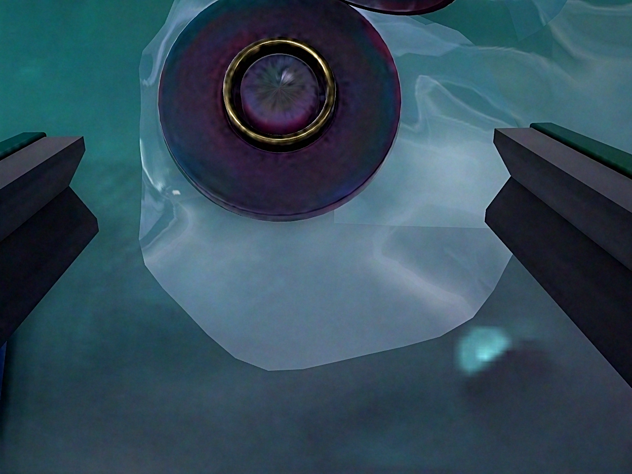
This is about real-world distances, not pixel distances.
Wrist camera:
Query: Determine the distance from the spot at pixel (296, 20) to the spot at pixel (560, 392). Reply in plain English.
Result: About 111 millimeters.
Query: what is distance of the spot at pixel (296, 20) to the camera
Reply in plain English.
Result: About 136 millimeters.
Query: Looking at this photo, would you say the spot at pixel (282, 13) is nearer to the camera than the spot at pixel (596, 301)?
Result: Nope.
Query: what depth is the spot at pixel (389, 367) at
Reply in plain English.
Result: Looks like 142 millimeters.
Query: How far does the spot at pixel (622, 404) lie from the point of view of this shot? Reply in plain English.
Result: It's 142 millimeters away.
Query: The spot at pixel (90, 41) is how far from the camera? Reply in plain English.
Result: Close to 153 millimeters.
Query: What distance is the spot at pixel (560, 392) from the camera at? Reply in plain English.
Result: It's 143 millimeters away.
